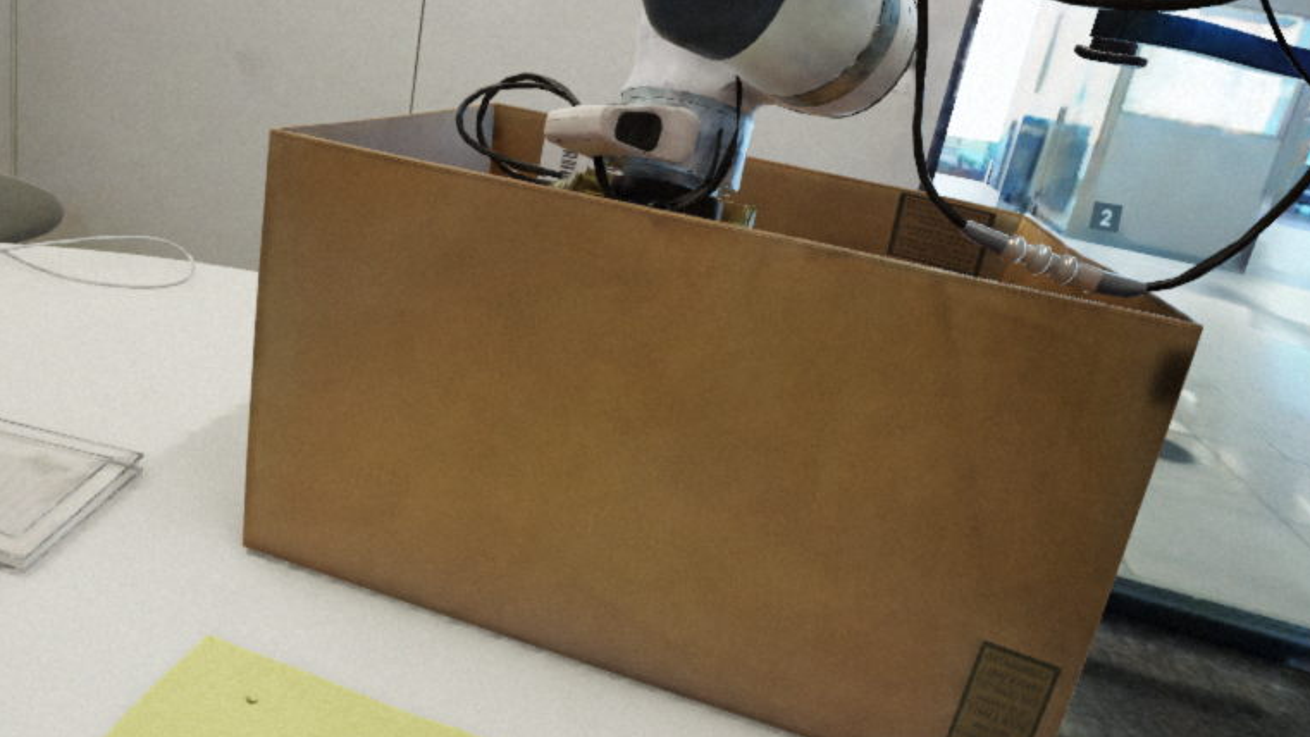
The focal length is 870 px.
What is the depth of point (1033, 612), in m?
0.418
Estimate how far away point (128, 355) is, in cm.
76.8
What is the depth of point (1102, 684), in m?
1.717
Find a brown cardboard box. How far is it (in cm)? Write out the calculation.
Location: (648, 470)
Opposite edges: (260, 259), (1123, 552)
Span in the image = sqrt((1123 - 260)^2 + (552 - 259)^2) = 911 px
True span: about 45.9 cm
Depth = focal length * true span / span in the image = 870 * 45.9 / 911 = 43.8 cm
